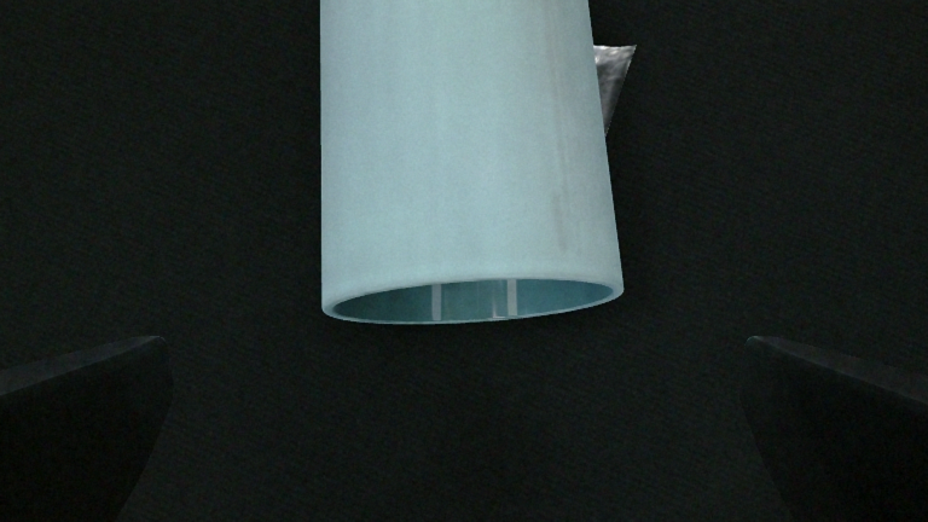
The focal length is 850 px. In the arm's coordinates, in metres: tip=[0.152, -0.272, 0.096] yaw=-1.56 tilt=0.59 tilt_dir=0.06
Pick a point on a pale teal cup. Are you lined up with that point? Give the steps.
Pale teal cup: at (434, 225)
Where the gripper would land: (471, 378)
Error right in the picture ≈ -0.007 m
Error up in the picture ≈ 0.028 m
Picture right, in the arm's axes = (cos(yaw), sin(yaw)) = (cos(-1.56), sin(-1.56)) = (0.011, -1.000)
Picture up, in the arm's axes = (-sin(yaw), cos(yaw)) = (1.000, 0.011)
Move = error right × picture right + error up × picture up = -0.007 × (0.011, -1.000) + 0.028 × (1.000, 0.011) = (0.028, 0.007) m
Target = tip + move = (0.152, -0.272) + (0.028, 0.007) = (0.180, -0.265) m
Length of the move = √(0.028² + 0.007²) = 0.029 m
Lined up (within 0.02 m)? 0.029 ≥ 0.02, so no
